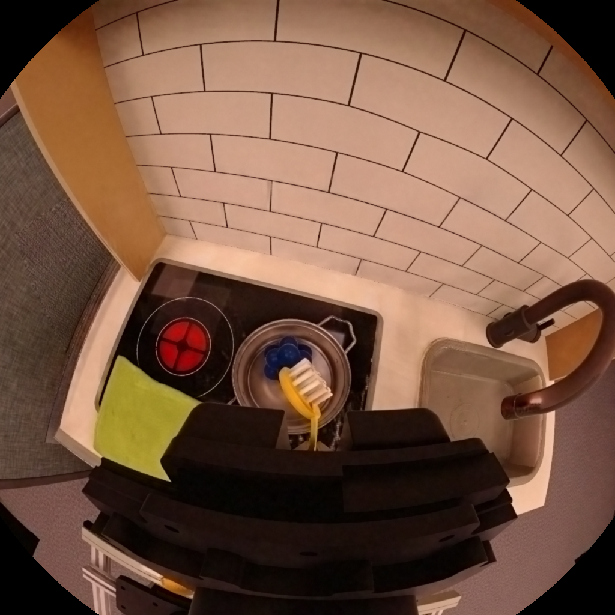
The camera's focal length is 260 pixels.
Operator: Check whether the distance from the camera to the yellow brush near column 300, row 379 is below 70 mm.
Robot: no
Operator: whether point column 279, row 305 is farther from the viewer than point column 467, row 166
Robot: yes
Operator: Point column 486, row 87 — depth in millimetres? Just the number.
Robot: 81
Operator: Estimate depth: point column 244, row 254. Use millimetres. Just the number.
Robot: 287
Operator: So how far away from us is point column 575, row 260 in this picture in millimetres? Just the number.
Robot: 156
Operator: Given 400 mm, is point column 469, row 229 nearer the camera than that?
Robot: yes
